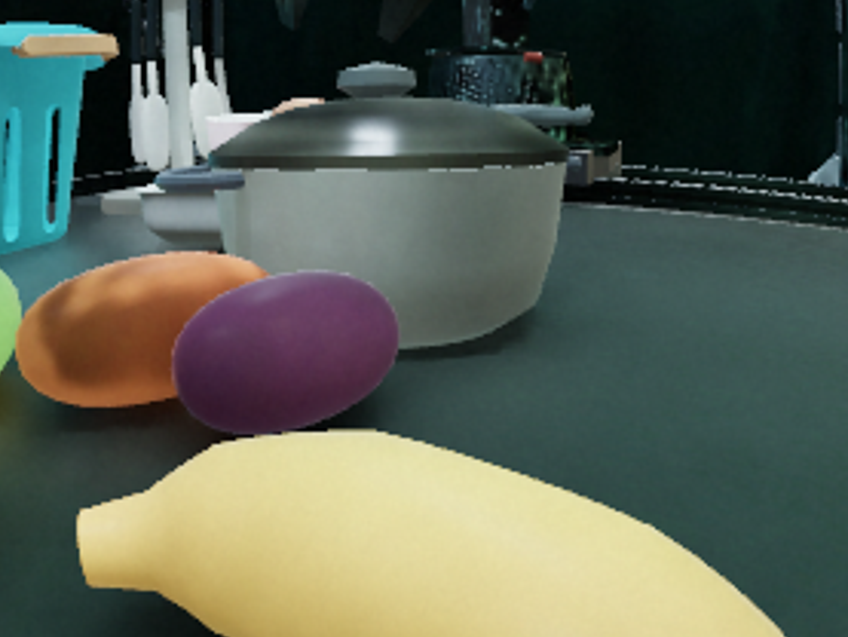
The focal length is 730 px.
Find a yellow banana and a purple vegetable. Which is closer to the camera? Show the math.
Yellow banana: at (295, 549), depth ~ 7.1 cm
Purple vegetable: at (313, 350), depth ~ 14.4 cm
Comparison: 7.1 < 14.4
Closer: yellow banana
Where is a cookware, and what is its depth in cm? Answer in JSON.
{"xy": [451, 133], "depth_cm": 18.6}
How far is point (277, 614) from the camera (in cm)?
7.1
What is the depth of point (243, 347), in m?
0.139
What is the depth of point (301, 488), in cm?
7.6
